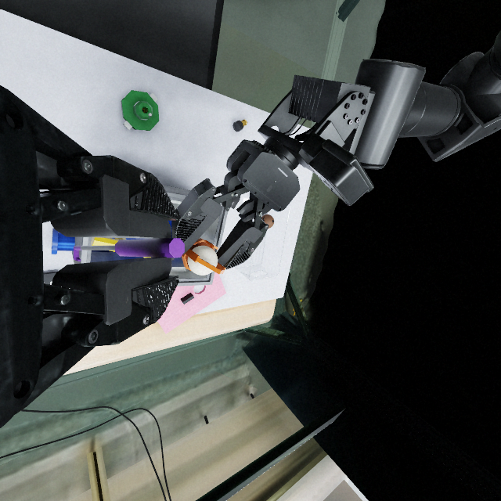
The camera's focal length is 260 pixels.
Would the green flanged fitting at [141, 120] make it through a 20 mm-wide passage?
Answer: No
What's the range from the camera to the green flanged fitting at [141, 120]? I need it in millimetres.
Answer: 440 mm
